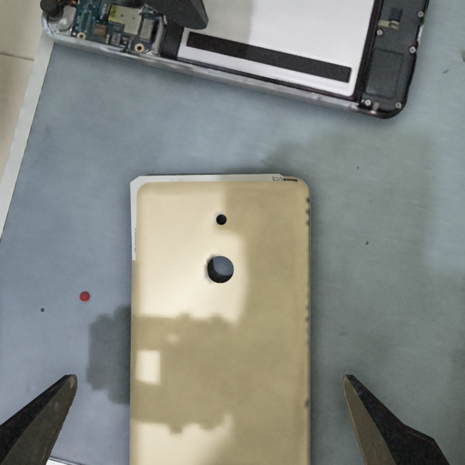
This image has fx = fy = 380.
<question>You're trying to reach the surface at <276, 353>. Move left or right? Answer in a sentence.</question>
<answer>For alignment with the surface at <276, 353>, the direction of travel is right.</answer>
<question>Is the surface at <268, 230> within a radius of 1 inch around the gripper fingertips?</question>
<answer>no</answer>
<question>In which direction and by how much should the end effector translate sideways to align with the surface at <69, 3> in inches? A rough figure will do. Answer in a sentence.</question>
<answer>The horizontal offset in the image from the tool tip to the surface at <69, 3> is 2 inches left.</answer>
